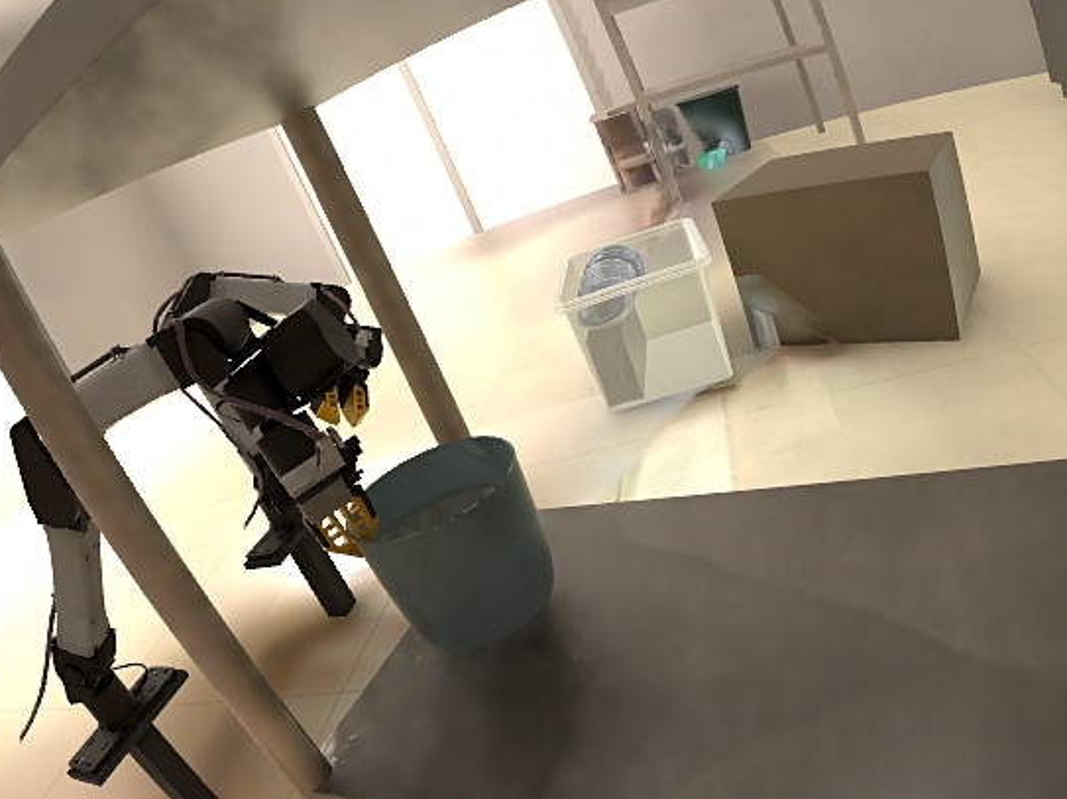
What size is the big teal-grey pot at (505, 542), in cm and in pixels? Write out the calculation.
Actual size ≈ 16.3 cm
Edges: (381, 585), (536, 508)
Size in pixels = √((536 − 381)² + (585 − 508)²) = 173 px
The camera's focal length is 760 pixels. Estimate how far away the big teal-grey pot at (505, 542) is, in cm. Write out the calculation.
Distance from the camera = focal length × actual size ÷ size in pixels = 760 × 16.3 ÷ 173 = 71.6 cm
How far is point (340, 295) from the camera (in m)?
1.208
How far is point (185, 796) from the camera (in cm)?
98.0
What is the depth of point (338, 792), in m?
0.676
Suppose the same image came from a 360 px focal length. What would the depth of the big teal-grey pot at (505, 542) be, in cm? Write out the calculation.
Distance from the camera = focal length × actual size ÷ size in pixels = 360 × 16.3 ÷ 173 = 33.9 cm
